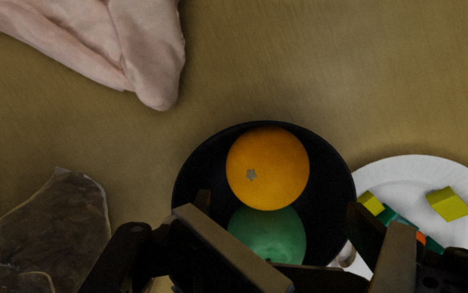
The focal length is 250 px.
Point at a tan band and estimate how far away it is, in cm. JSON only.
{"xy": [353, 254], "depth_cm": 30.3}
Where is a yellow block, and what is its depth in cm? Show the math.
Position in the image: (451, 200)
Opposite edges: (438, 213), (457, 194)
Apparent size = sqrt((457 - 438)^2 + (213 - 194)^2) = 27 px
Actual size ≈ 2.9 cm
Distance from the camera = focal length * actual size / apparent size = 250 * 2.9 / 27 = 26.9 cm
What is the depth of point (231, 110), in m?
0.27
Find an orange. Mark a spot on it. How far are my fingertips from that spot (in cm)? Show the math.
Where the fingertips would meet: pixel (274, 200), depth ≈ 16.8 cm
Orange: pixel (273, 174), depth ≈ 19.4 cm
Ahead = object depth - fingertip depth = 19.4 - 16.8 = 2.6 cm
Right of the fingertips ≈ 0.4 cm
Down from the fingertips ≈ -1.5 cm
Straight-line distance = sqrt(ahead^2 + right^2 + down^2) = sqrt(2.6^2 + 0.4^2 + (-1.5)^2) = 3.0 cm
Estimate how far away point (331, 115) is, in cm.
27.2
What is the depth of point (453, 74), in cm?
25.9
